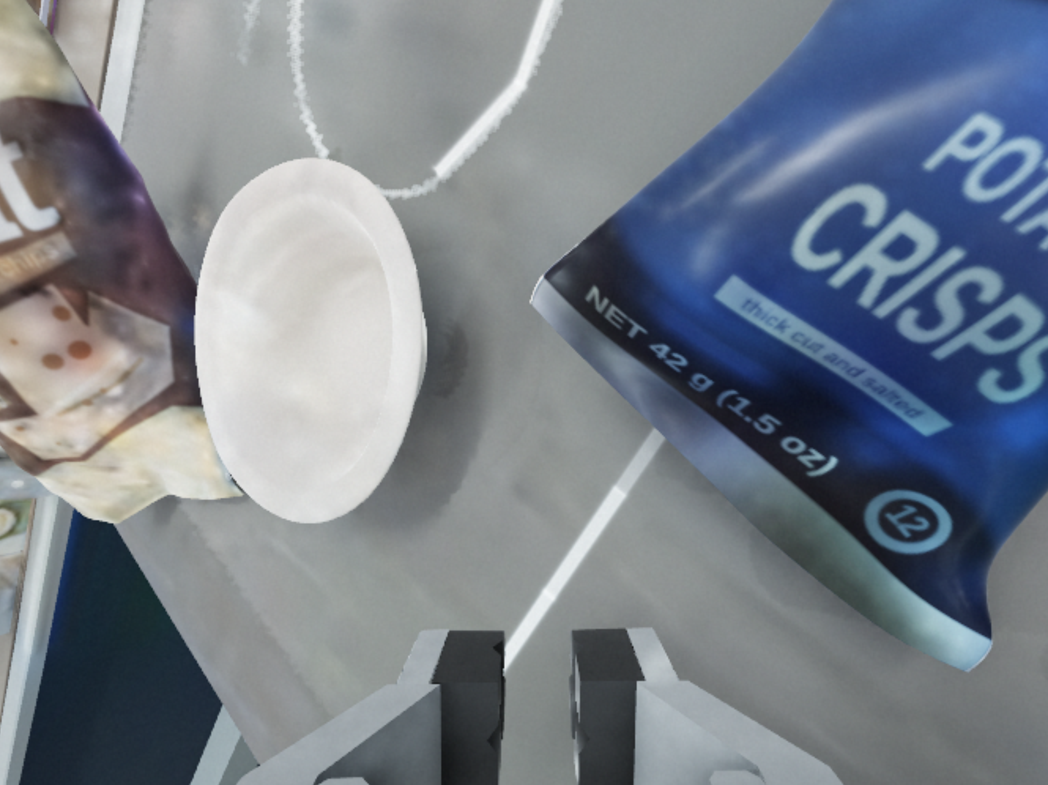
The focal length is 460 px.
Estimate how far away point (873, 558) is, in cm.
10.4
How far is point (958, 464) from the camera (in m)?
0.09
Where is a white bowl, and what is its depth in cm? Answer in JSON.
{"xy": [281, 420], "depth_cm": 23.6}
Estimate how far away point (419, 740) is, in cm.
6.2
